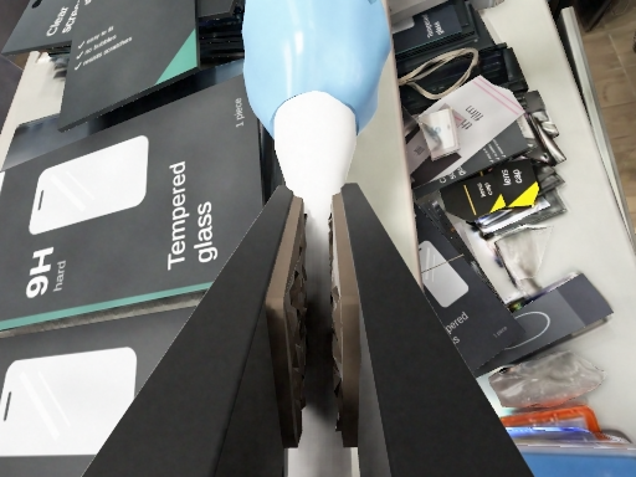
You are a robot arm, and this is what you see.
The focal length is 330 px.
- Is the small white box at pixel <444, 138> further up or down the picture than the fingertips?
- Up.
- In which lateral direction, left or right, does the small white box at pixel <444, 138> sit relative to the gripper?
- Right.
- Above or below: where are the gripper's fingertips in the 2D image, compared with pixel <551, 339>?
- Above.
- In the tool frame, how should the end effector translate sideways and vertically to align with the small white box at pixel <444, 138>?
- Right by 15.8cm, down by 2.5cm.
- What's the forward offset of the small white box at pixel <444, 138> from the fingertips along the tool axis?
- 37.5cm.
